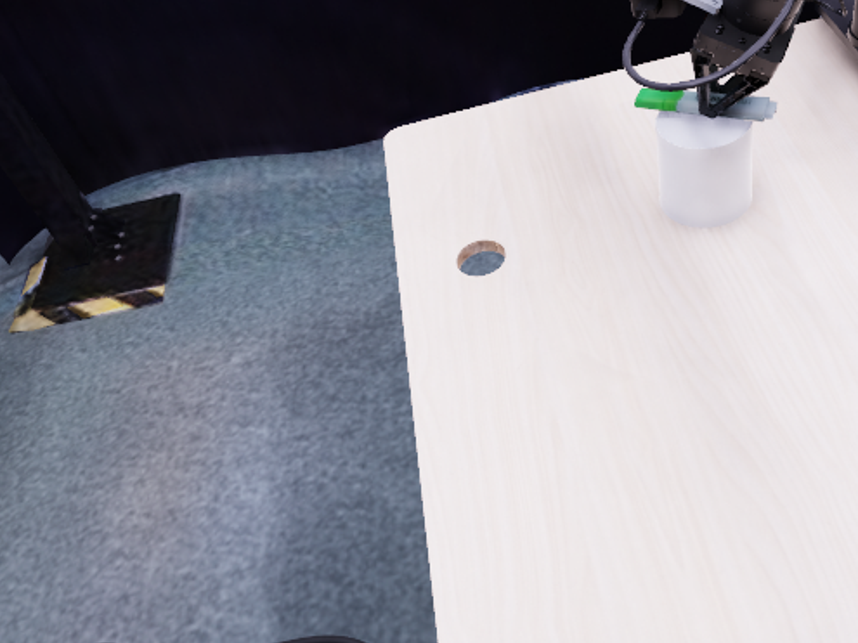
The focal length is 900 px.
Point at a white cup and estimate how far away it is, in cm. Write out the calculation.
Location: (723, 174)
Edges: (658, 169), (751, 169)
Apparent size = 751 − 658 = 93 px
Real size ≈ 8.2 cm
Distance from the camera = focal length × real size ÷ apparent size = 900 × 8.2 ÷ 93 = 79.4 cm
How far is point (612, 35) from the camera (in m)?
1.982
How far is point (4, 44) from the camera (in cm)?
192.3
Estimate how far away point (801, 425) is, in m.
0.680
